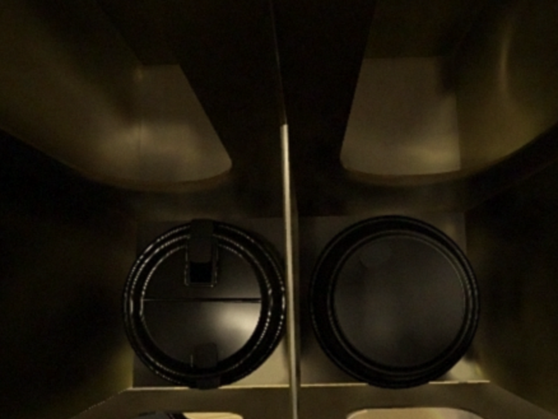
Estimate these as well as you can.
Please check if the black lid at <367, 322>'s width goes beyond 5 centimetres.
yes
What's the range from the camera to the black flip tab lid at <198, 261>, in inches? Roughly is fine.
8 inches
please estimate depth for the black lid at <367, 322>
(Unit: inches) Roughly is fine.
7 inches
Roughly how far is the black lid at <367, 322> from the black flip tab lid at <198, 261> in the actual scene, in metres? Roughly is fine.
0.09 metres
